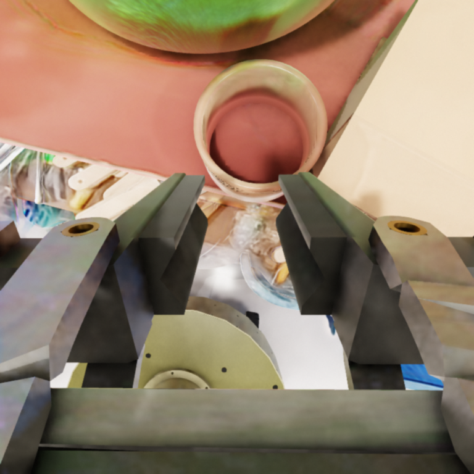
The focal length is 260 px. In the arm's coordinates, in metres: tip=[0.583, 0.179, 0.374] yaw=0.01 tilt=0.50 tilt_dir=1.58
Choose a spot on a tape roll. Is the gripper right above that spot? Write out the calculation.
Tape roll: pixel (227, 85)
Where the gripper would land: (241, 235)
Gap right in the picture: about -0.009 m
Gap up in the picture: about 0.089 m
Picture right, in the arm's axes = (cos(yaw), sin(yaw)) = (cos(0.01), sin(0.01)) = (1.000, 0.010)
Picture up, in the arm's axes = (-sin(yaw), cos(yaw)) = (-0.010, 1.000)
Move = gap right * picture right + gap up * picture up = -0.009 * (1.000, 0.010) + 0.089 * (-0.010, 1.000) = (-0.010, 0.089) m
New position = tip + move = (0.583, 0.179) + (-0.010, 0.089) = (0.573, 0.268) m
Distance to move = sqrt((-0.010)^2 + 0.089^2) = 0.090 m
Lined up (within 0.02 m)? 0.090 >= 0.02, so no
